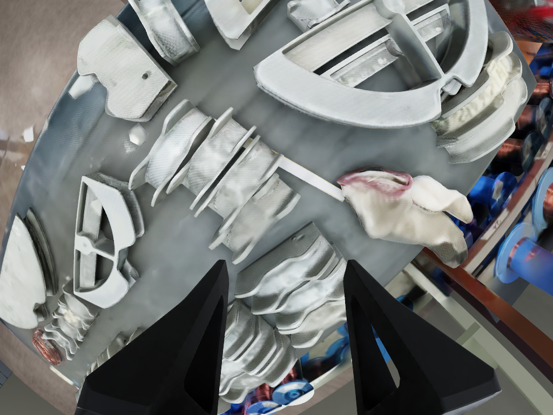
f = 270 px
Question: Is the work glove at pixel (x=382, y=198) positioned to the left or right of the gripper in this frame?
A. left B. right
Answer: B

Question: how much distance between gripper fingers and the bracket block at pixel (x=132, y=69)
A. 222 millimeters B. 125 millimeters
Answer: A

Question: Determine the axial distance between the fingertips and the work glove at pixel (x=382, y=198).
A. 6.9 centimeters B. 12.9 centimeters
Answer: B

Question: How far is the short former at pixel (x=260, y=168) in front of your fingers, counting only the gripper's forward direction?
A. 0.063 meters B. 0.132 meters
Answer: B

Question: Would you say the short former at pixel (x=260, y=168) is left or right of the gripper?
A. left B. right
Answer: A

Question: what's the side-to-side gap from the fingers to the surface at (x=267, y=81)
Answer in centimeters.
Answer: left 1.1 centimeters

